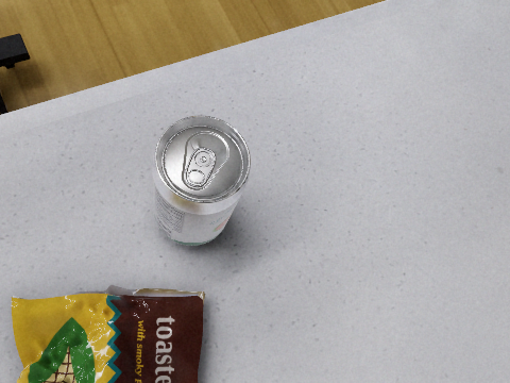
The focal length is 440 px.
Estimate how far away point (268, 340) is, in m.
0.32
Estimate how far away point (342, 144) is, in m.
0.39
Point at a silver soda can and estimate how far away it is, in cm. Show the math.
Pixel: (200, 155)
Edge pixels: (153, 180), (247, 180)
Apparent size = 247 - 153 = 94 px
Real size: about 5.4 cm
Distance from the camera = focal length * real size / apparent size = 440 * 5.4 / 94 = 25.3 cm
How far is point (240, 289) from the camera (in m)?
0.33
